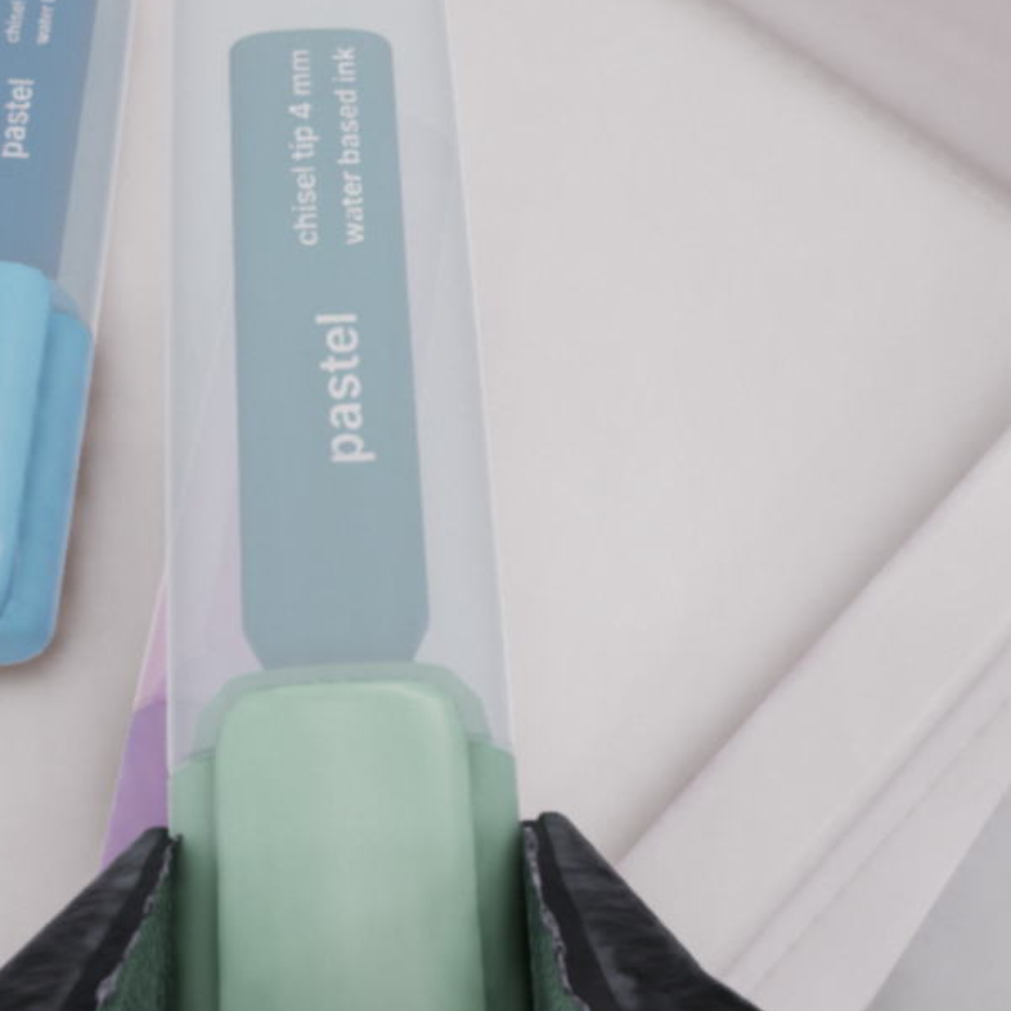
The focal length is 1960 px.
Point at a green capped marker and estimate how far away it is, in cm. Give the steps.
Location: (285, 44)
Endpoints: (166, 306), (475, 288)
Size in the image = √((475 − 166)² + (306 − 288)²) = 310 px
True size ≈ 2.4 cm
Depth = focal length × true size ÷ size in the image = 1960 × 2.4 ÷ 310 = 15.2 cm
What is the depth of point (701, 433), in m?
0.233
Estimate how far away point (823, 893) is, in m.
0.204
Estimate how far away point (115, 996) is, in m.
0.106
